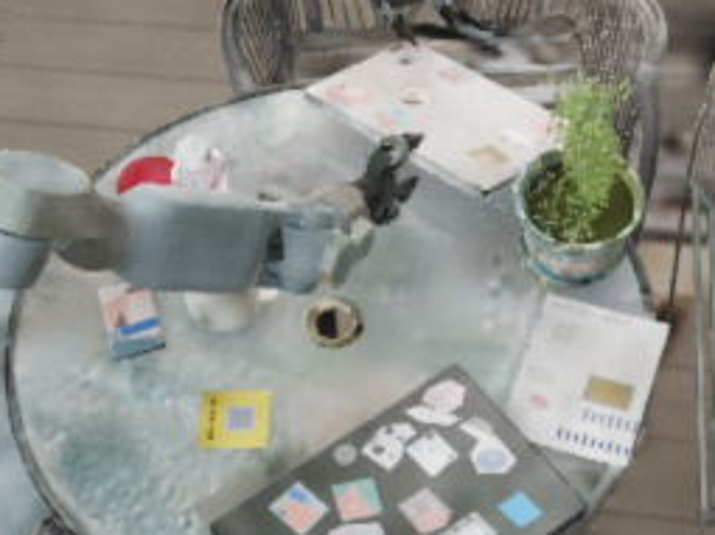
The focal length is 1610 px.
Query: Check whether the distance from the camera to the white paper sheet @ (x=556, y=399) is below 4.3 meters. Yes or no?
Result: Yes
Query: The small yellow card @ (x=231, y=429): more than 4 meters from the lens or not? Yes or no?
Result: No
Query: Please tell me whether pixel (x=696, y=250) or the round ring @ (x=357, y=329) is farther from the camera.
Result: Pixel (x=696, y=250)
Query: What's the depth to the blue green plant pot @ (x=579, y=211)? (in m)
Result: 1.94 meters
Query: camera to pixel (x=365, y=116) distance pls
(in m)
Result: 2.08 meters
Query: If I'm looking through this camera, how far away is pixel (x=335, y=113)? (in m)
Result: 2.09 meters
